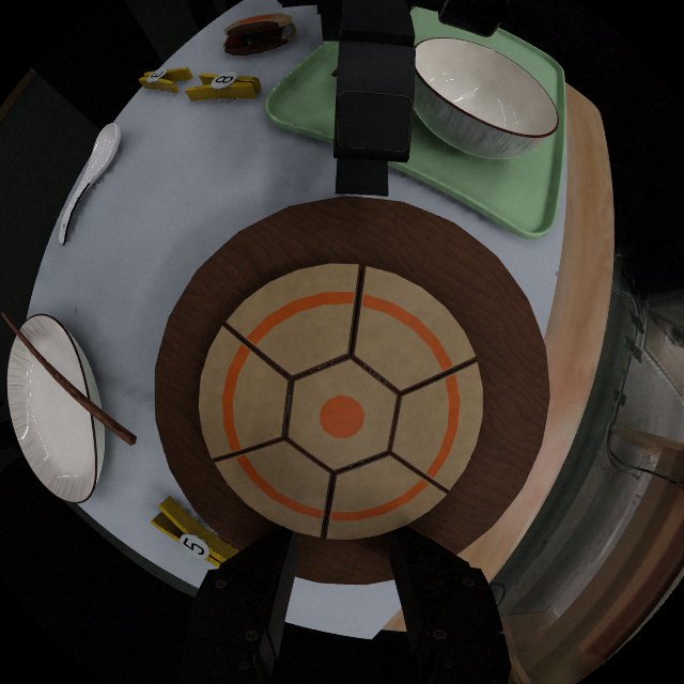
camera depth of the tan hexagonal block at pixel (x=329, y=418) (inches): 4.5
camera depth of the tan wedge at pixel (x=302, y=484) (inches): 4.4
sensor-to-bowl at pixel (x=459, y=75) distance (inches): 6.1
